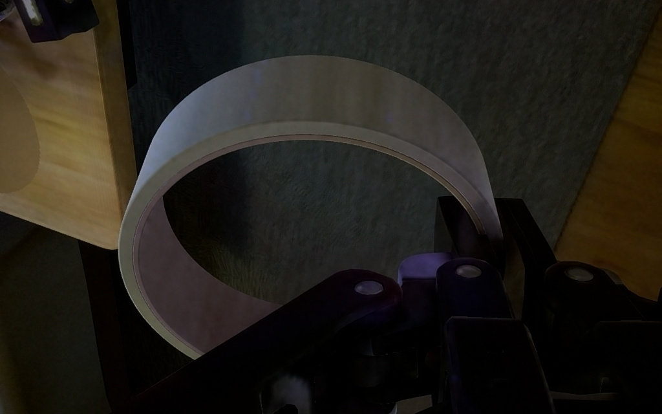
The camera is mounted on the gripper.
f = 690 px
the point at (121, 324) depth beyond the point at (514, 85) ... 86 centimetres
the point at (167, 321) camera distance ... 17 centimetres
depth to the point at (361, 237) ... 142 centimetres
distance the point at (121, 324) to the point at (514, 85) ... 135 centimetres
